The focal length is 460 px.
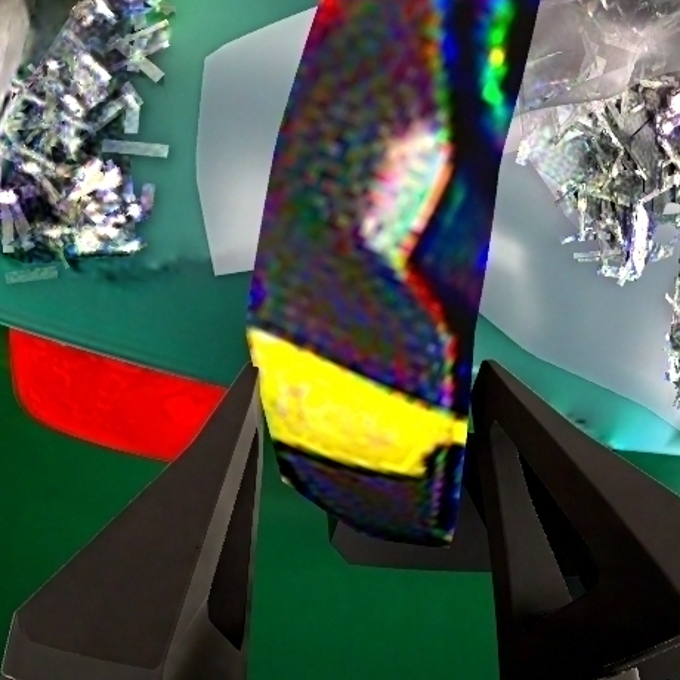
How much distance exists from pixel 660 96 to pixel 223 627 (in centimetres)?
24.5

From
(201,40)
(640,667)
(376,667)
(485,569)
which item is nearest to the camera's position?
(640,667)

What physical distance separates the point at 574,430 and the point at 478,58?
0.222 ft

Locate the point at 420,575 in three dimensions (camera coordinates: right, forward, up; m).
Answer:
(0.261, 1.307, -0.742)

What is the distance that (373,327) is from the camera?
0.091 m

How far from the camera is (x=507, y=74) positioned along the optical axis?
0.067 m

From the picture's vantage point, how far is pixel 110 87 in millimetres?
144

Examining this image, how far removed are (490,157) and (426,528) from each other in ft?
0.309

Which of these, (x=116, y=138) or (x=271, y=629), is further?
(x=271, y=629)

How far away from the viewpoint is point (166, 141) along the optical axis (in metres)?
0.156

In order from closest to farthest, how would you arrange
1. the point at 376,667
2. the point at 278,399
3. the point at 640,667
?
the point at 640,667 → the point at 278,399 → the point at 376,667

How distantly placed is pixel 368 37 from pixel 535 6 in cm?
3.1

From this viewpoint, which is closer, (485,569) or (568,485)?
(568,485)

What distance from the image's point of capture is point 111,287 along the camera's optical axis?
173 millimetres

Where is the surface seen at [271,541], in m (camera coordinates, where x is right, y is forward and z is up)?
(-0.187, 1.209, -0.574)

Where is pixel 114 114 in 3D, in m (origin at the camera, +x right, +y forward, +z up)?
(-0.086, 0.147, 0.086)

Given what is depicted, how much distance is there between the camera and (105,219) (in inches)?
6.21

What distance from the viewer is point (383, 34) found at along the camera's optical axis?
0.065 metres

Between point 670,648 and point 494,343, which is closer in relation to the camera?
point 670,648

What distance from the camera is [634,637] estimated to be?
4.6cm

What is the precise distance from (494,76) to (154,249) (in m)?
0.144

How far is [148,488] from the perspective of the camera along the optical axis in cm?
5.9

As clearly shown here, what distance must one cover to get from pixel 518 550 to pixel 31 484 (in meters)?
1.438
